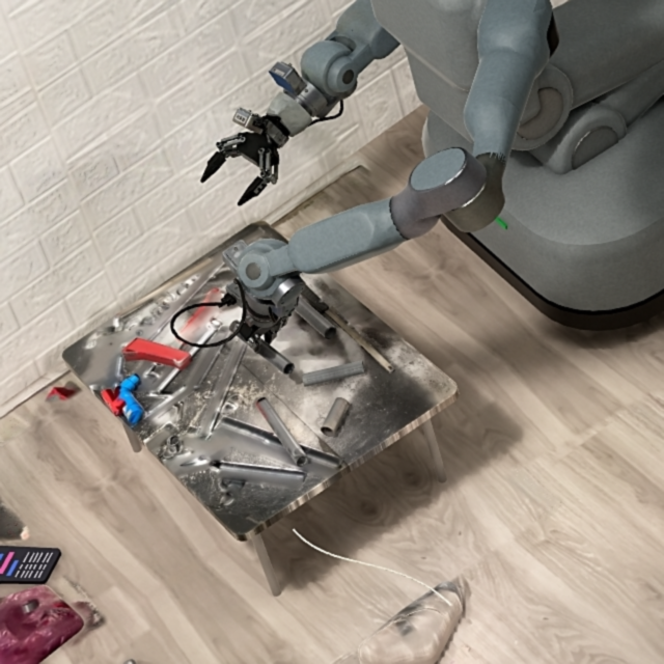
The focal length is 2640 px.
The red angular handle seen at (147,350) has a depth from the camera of 4.47 meters.
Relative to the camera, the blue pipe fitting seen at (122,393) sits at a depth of 4.40 meters.
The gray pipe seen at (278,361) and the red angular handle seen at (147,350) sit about 0.27 meters from each other.
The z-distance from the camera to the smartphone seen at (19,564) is 4.54 meters.
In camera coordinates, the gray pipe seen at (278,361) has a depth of 4.31 meters.
